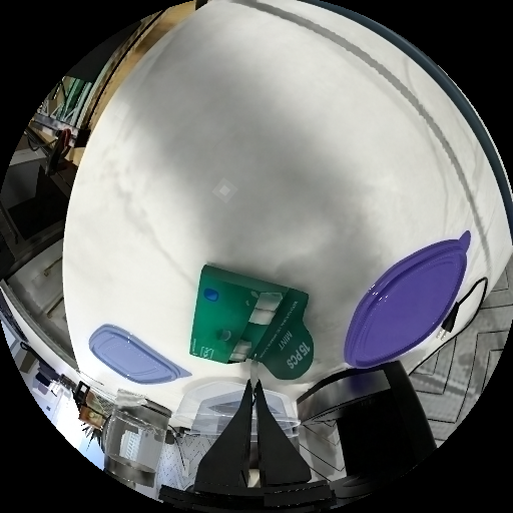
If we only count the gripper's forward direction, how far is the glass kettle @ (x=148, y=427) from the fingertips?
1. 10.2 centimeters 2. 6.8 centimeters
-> 2
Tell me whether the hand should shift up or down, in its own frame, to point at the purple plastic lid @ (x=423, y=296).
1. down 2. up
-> 2
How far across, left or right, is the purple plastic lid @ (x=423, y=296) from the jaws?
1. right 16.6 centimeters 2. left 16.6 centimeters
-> 1
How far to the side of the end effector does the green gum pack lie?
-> Right 0.1 centimeters
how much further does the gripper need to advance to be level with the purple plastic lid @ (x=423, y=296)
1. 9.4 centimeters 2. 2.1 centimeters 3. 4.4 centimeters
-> 2
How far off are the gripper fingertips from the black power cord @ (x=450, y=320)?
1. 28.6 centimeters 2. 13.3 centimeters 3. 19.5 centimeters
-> 1
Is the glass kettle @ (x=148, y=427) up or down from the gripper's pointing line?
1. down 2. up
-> 1
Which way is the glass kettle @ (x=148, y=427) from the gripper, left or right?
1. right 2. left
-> 2
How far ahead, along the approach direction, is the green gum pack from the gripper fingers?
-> 0.7 centimeters
